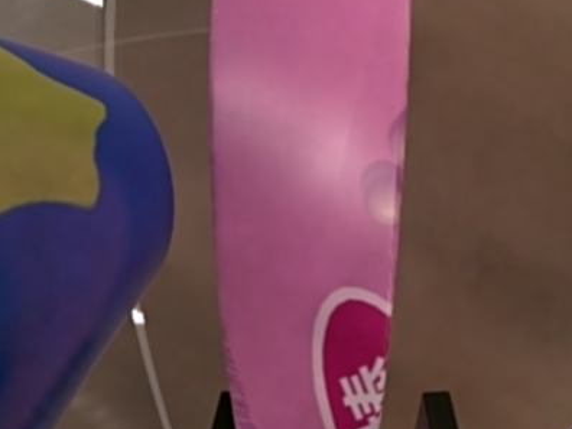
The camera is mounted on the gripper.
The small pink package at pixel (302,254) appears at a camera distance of 7 cm.
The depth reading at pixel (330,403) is 7 cm.
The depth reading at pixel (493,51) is 17 cm.
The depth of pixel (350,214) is 6 cm.
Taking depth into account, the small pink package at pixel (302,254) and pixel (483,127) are 15 cm apart.
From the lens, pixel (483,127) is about 18 cm away.
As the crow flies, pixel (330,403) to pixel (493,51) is 17 cm.
